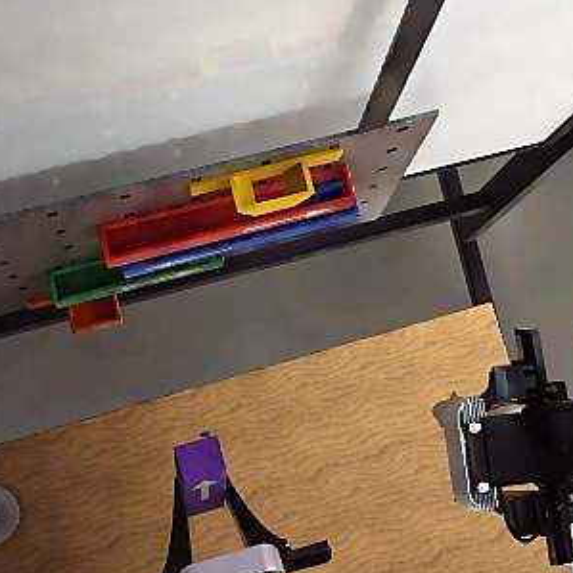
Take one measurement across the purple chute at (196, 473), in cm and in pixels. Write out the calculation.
Real size: about 3.6 cm
Edges: (178, 479), (225, 466)
Size in the image = sqrt((225 - 178)^2 + (479 - 466)^2) = 49 px
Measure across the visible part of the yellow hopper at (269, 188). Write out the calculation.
Real size: about 3.3 cm
Edges: (264, 165), (275, 210)
Size in the image = sqrt((275 - 264)^2 + (210 - 165)^2) = 46 px
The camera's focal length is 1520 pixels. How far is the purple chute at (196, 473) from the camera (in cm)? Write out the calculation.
Depth = focal length * real size / size in the image = 1520 * 3.6 / 49 = 111.7 cm
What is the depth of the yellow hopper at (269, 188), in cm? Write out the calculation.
Depth = focal length * real size / size in the image = 1520 * 3.3 / 46 = 109.0 cm
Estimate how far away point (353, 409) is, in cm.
140.9
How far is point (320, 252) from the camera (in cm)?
183.6
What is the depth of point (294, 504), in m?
1.382
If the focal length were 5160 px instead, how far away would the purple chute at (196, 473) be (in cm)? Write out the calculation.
Depth = focal length * real size / size in the image = 5160 * 3.6 / 49 = 379.1 cm
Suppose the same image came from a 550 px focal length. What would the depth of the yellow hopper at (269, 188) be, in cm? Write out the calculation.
Depth = focal length * real size / size in the image = 550 * 3.3 / 46 = 39.5 cm
